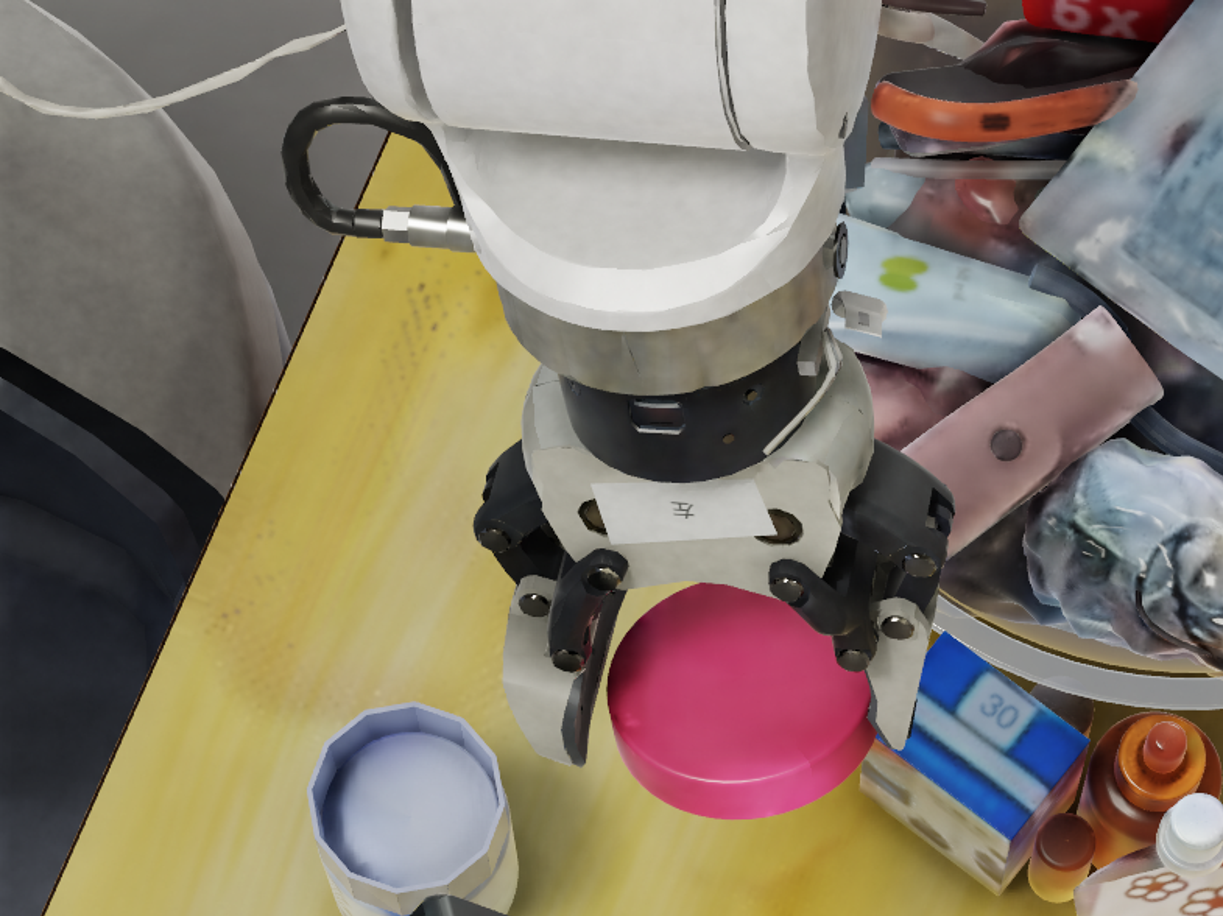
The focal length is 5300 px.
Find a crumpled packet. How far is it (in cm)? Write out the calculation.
Position in the image: (1166, 547)
Edge pixels: (1162, 654), (1213, 469)
Apparent size = √((1213 - 1162)² + (654 - 469)²) = 192 px
Actual size ≈ 5.3 cm
Depth = focal length · actual size / apparent size = 5300 · 5.3 / 192 = 146.3 cm
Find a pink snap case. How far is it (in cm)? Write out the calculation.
Position in the image: (988, 465)
Edge pixels: (990, 387), (1057, 476)
Apparent size = √((1057 - 990)² + (476 - 387)²) = 111 px
Actual size ≈ 3.1 cm
Depth = focal length · actual size / apparent size = 5300 · 3.1 / 111 = 148.0 cm
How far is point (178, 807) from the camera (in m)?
1.510
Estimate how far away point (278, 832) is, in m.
1.510
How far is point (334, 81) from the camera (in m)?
2.255
